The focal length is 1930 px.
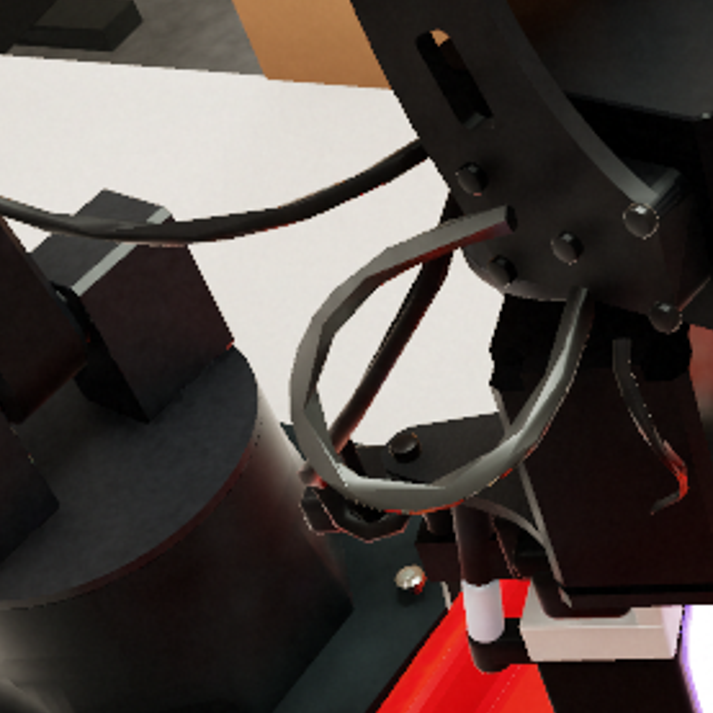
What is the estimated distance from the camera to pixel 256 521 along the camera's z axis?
489 millimetres

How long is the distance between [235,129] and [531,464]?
1.688 feet

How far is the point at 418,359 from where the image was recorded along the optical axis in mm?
625

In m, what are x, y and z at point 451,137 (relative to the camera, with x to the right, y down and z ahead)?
(0.012, -0.028, 0.249)

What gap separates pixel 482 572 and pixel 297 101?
0.46 metres

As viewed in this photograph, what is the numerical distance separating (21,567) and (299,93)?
343mm

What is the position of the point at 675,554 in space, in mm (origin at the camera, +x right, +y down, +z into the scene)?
(47, 29, 280)

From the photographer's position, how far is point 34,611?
0.47m

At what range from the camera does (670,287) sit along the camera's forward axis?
0.779ft

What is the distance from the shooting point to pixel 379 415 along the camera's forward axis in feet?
2.00

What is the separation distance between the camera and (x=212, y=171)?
75.6 centimetres

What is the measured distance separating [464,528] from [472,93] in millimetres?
100

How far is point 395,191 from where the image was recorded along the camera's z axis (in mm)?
703

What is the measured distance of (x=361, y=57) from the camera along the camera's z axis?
0.76 m

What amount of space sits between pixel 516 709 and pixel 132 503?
114mm

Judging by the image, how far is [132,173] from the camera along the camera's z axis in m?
0.78

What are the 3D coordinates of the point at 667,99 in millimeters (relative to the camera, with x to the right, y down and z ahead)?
(37, -31, 233)

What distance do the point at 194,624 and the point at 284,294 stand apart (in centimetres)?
21.4
